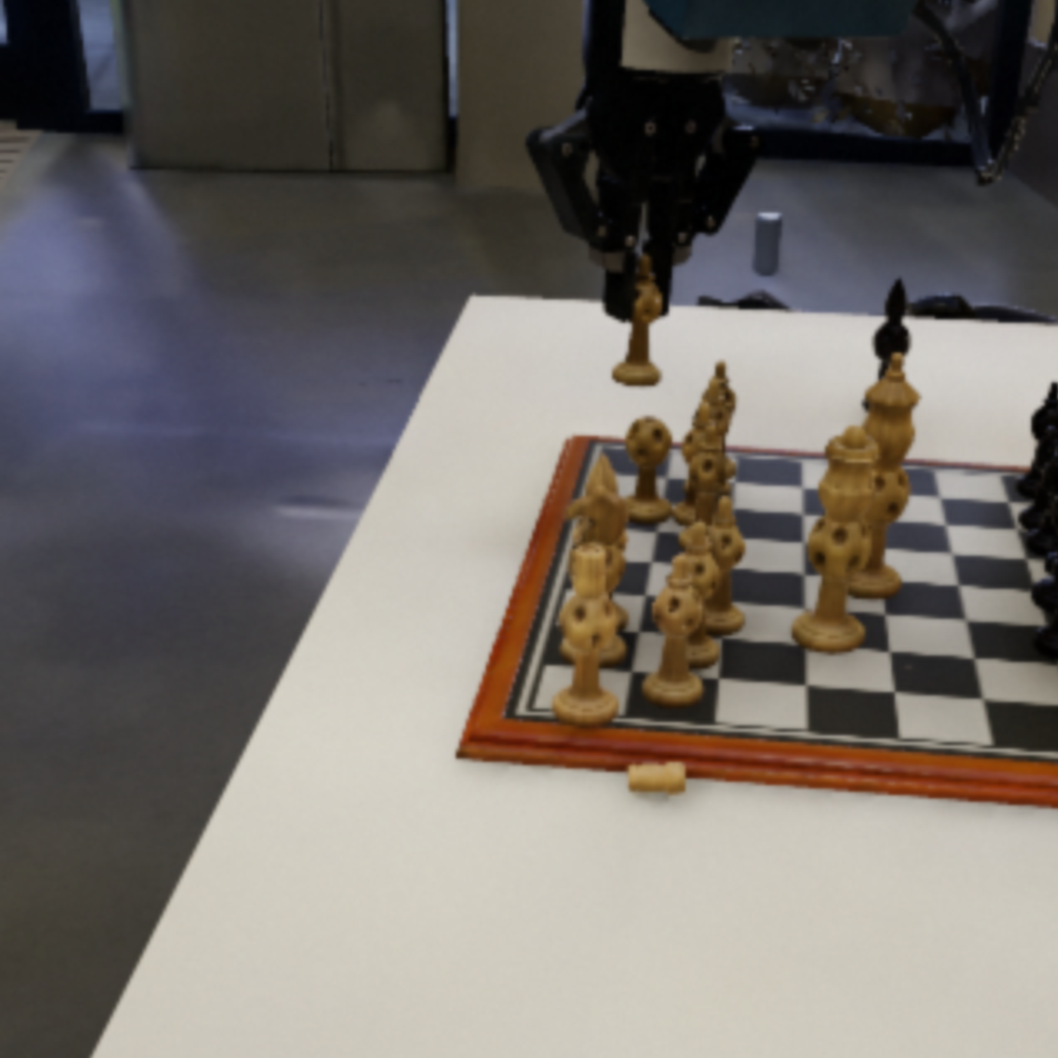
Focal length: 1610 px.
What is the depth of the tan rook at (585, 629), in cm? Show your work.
Real size ≈ 7.9 cm
Edge pixels: (585, 545), (585, 728)
Apparent size = 728 - 545 = 183 px
Depth = focal length * real size / apparent size = 1610 * 7.9 / 183 = 69.5 cm
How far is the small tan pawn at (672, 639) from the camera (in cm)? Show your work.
Real size ≈ 6.6 cm
Edge pixels: (672, 558), (672, 708)
Apparent size = 708 - 558 = 150 px
Depth = focal length * real size / apparent size = 1610 * 6.6 / 150 = 70.8 cm
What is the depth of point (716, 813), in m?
0.66
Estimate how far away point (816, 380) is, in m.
1.15
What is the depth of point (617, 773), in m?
0.68
